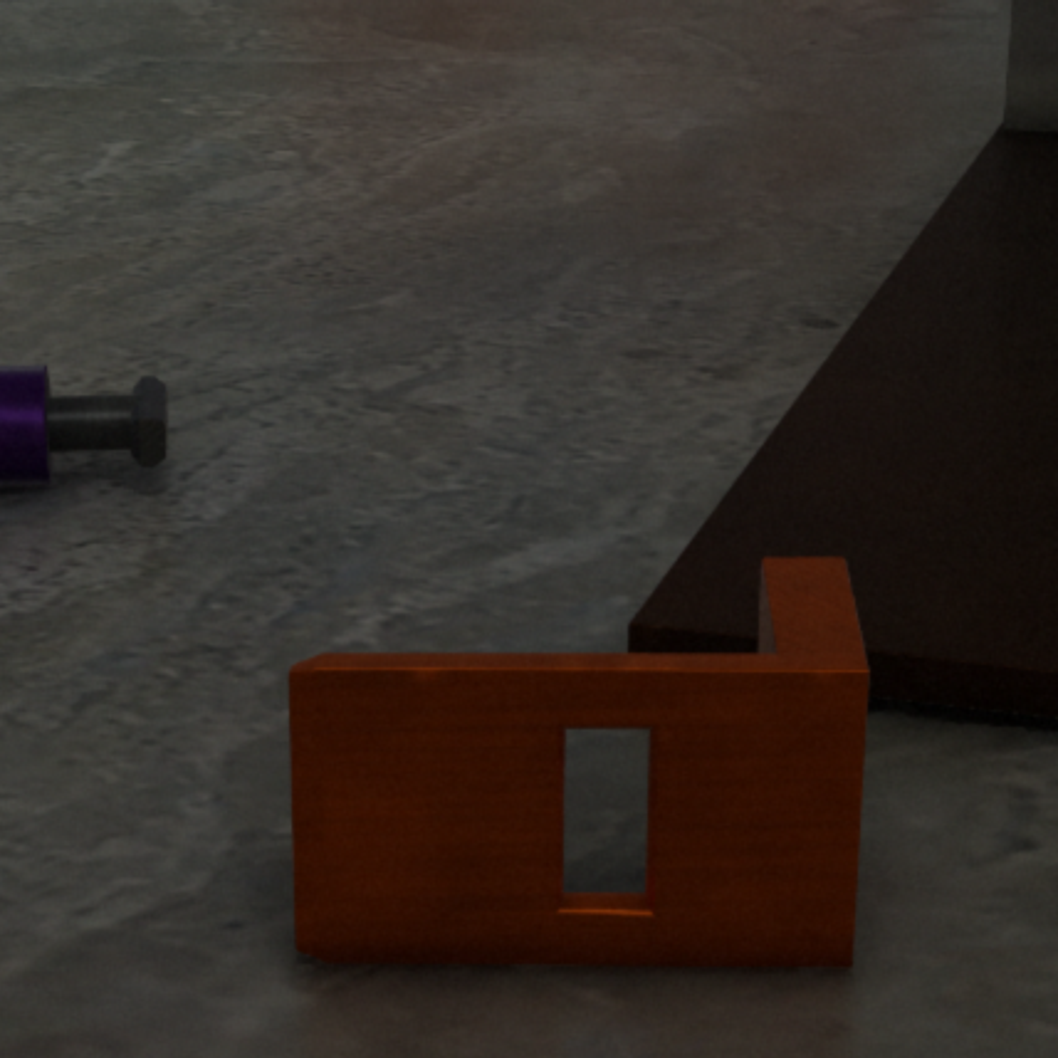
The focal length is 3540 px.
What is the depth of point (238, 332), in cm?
50.9
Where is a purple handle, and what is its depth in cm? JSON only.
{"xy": [6, 431], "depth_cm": 44.5}
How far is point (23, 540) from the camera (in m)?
0.44
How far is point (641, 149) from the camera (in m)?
0.59
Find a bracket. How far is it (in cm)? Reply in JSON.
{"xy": [750, 777], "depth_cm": 32.0}
